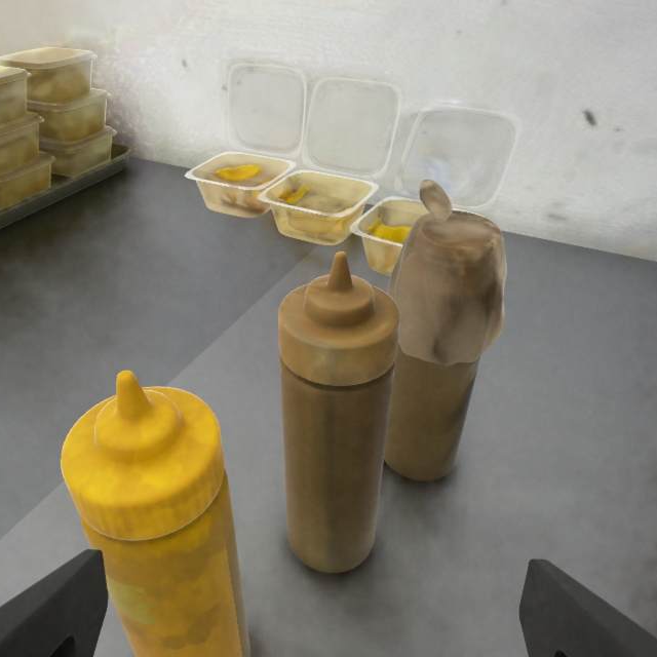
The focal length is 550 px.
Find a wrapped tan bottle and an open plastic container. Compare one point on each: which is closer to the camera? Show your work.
Wrapped tan bottle: at (467, 297), depth ≈ 29.5 cm
Open plastic container: at (351, 141), depth ≈ 72.4 cm
Comparison: 29.5 < 72.4
Answer: wrapped tan bottle
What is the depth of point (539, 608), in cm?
9.6
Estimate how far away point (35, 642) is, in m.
0.08
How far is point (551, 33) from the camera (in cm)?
57.7
